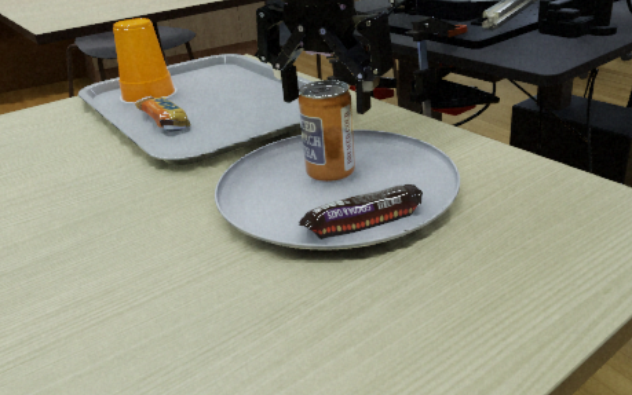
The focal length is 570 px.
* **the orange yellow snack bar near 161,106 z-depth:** 83.6 centimetres.
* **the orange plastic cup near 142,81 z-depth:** 92.1 centimetres.
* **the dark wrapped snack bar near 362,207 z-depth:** 55.6 centimetres.
